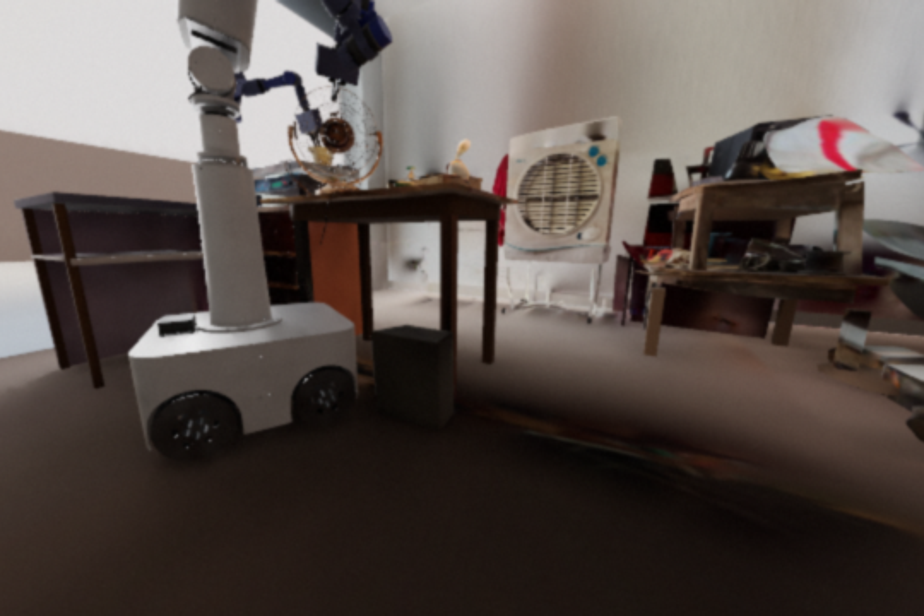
Q1. So how far is the white air cooler at x=577, y=211 from the dark grey box at x=416, y=372?
A1. 6.0 feet

Q2. How wide must the gripper open to fit around the dark grey box at x=416, y=372?
A2. 0.9 feet

Q3. At what distance from the camera does the dark grey box at x=416, y=372 appear?
A3. 3.5 feet

